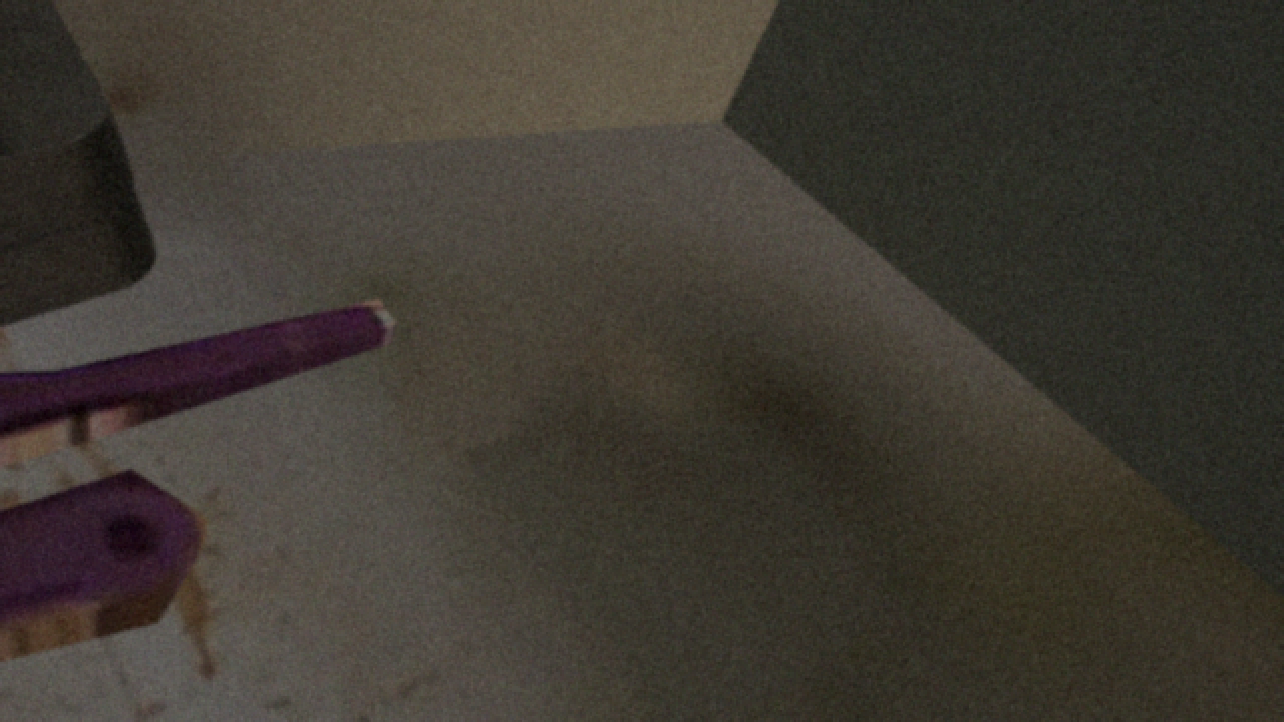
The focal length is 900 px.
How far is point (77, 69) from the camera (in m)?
0.10
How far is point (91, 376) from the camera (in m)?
0.26
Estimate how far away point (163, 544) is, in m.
0.19
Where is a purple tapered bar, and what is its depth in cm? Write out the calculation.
Position in the image: (129, 542)
Edges: (78, 486), (115, 633)
Size in the image = √((115 − 78)² + (633 − 486)²) = 152 px
True size ≈ 3.3 cm
Distance = focal length × true size / size in the image = 900 × 3.3 / 152 = 19.5 cm
